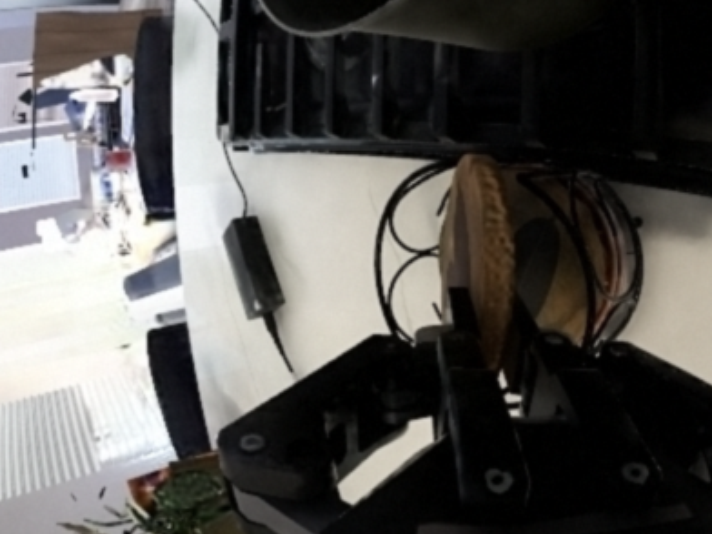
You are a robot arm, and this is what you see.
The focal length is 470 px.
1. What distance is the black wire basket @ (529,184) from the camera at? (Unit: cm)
16.4
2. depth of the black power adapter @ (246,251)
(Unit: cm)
52.0
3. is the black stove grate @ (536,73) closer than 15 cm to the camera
No
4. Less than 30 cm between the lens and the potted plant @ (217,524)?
No
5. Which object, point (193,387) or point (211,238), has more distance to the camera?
point (193,387)
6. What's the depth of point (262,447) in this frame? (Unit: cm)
8.3
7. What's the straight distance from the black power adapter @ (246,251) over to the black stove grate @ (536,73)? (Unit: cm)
38.6
